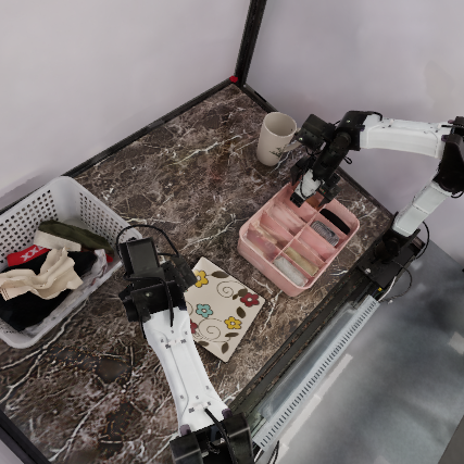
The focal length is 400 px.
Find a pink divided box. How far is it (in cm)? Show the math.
Position in the image: (268, 234)
Endpoints: (263, 205), (330, 262)
Size in the image = √((330 − 263)² + (262 − 205)²) = 88 px
Real size ≈ 24.1 cm
Distance from the camera = focal length × real size ÷ size in the image = 400 × 24.1 ÷ 88 = 109.5 cm
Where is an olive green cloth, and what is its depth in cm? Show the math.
Position in the image: (77, 237)
Endpoints: (36, 231), (108, 242)
Size in the image = √((108 − 36)² + (242 − 231)²) = 73 px
Real size ≈ 16.5 cm
Distance from the camera = focal length × real size ÷ size in the image = 400 × 16.5 ÷ 73 = 90.4 cm
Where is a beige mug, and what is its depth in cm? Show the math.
Position in the image: (275, 125)
Endpoints: (275, 163), (285, 114)
Size in the image = √((285 − 275)² + (163 − 114)²) = 50 px
Real size ≈ 14.3 cm
Distance from the camera = focal length × real size ÷ size in the image = 400 × 14.3 ÷ 50 = 114.4 cm
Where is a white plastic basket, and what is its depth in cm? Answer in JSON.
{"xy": [64, 208], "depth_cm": 97.9}
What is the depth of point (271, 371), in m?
0.984
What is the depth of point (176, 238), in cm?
106.1
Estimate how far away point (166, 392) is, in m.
0.904
